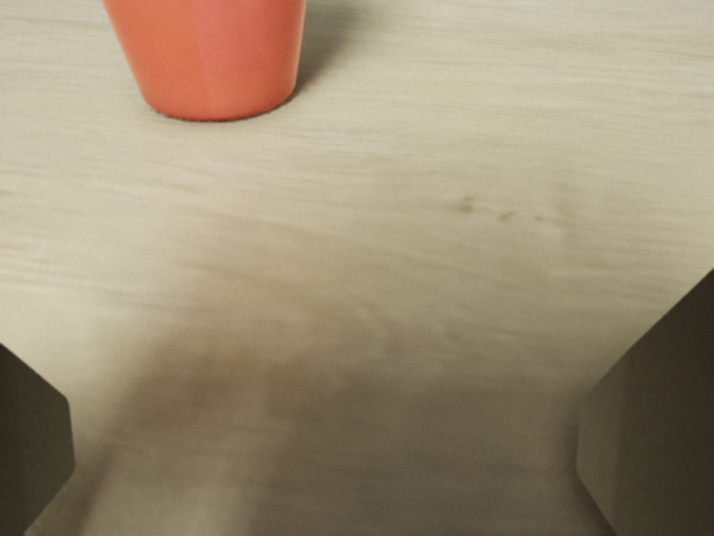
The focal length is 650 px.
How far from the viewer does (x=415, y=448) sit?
0.109 meters

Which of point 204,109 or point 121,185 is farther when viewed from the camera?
point 204,109

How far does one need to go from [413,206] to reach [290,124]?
5.6 cm

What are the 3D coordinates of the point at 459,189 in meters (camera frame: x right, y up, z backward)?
(0.027, 0.021, -0.171)

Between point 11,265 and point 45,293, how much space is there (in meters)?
0.014

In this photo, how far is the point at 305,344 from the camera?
0.127 metres

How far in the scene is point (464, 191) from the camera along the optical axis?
0.558 ft

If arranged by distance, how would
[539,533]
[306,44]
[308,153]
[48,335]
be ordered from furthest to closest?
1. [306,44]
2. [308,153]
3. [48,335]
4. [539,533]

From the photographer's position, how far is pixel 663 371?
7.0 centimetres

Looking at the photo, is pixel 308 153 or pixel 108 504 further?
pixel 308 153

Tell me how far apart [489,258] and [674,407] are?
3.24 inches

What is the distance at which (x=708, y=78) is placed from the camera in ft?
0.742

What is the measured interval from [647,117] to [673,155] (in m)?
0.024

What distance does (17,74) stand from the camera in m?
0.226

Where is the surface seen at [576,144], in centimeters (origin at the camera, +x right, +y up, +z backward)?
(6.4, 3.6, -19.0)

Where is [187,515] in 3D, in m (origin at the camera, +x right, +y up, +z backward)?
(-0.026, -0.038, -0.100)

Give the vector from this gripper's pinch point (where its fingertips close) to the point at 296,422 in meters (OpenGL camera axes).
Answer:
(-0.006, -0.003, -0.017)

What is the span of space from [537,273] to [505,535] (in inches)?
2.51

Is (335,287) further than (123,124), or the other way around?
(123,124)

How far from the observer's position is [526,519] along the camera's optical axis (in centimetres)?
9.9

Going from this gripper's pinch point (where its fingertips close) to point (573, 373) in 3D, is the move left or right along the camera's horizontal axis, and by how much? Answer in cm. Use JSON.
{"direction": "right", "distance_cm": 4.5}

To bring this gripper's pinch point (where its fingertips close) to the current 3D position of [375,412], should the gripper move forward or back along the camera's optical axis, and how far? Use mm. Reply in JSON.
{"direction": "forward", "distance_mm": 19}

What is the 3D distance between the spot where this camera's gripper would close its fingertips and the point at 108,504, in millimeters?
37

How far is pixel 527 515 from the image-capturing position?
10.0 centimetres

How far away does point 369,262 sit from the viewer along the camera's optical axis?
0.147m

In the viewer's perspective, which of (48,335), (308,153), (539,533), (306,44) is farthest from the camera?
(306,44)

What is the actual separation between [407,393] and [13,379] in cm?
6.5
